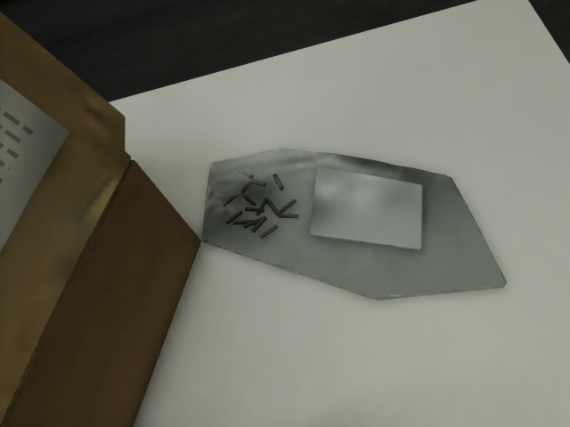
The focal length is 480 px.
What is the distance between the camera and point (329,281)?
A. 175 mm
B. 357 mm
B. 357 mm
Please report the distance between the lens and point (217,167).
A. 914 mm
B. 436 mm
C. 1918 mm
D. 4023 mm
B. 436 mm
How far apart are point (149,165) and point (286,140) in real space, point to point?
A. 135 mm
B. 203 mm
A. 135 mm
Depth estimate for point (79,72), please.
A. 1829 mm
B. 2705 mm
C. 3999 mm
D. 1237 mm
A. 1829 mm
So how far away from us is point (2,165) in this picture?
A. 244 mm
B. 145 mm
A. 244 mm
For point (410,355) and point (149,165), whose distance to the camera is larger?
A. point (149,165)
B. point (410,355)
A. point (149,165)
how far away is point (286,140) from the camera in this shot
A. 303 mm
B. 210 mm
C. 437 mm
C. 437 mm
